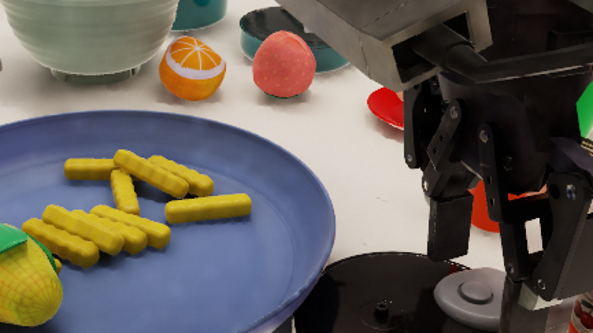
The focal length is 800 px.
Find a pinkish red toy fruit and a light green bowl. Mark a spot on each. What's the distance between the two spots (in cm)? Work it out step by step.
Pinkish red toy fruit: pixel (282, 59), depth ≈ 63.4 cm
Light green bowl: pixel (78, 23), depth ≈ 61.0 cm
Difference across the image ≈ 15.7 cm
Depth difference = 63.4 - 61.0 = 2.4 cm
Straight-line distance = √(difference across the image² + depth difference²) = √(15.7² + 2.4²) = 15.9 cm
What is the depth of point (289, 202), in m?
0.48
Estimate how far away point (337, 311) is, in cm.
39.6
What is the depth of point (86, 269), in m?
0.43
